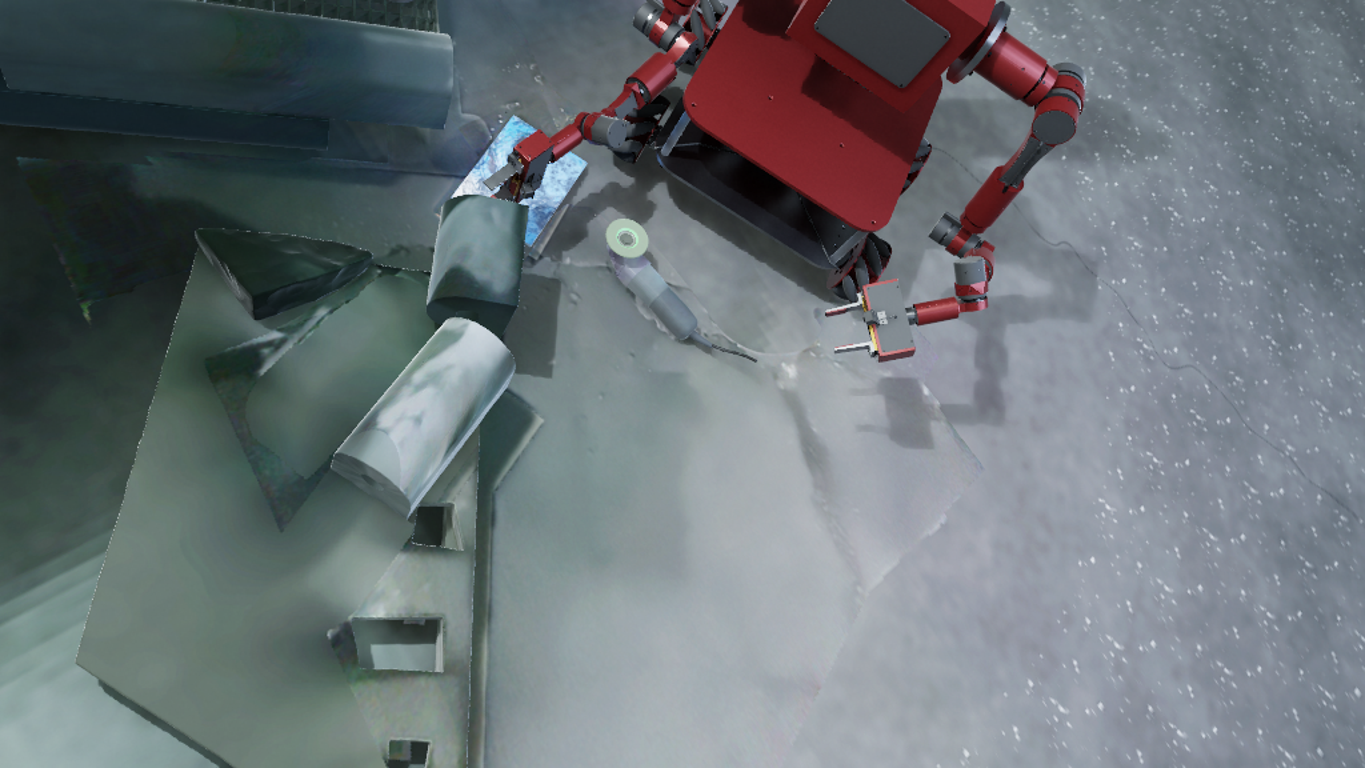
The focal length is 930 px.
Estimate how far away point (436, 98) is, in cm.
186.5
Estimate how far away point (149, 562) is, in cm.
153.2
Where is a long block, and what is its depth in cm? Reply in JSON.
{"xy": [92, 112], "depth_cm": 174.7}
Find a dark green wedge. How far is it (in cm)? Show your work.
Position in the image: (325, 264)
Opposite edges: (278, 314), (284, 233)
Apparent span = √((284 - 278)² + (314 - 233)²) = 81 px
True span ≈ 15.6 cm
Depth = focal length · true span / apparent span = 930 · 15.6 / 81 = 179.1 cm
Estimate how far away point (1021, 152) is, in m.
1.931
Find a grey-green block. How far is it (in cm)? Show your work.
Position in the image: (484, 263)
Opposite edges: (433, 258), (522, 271)
Apparent span = √((522 - 433)² + (271 - 258)²) = 90 px
True span ≈ 17.5 cm
Depth = focal length · true span / apparent span = 930 · 17.5 / 90 = 180.8 cm
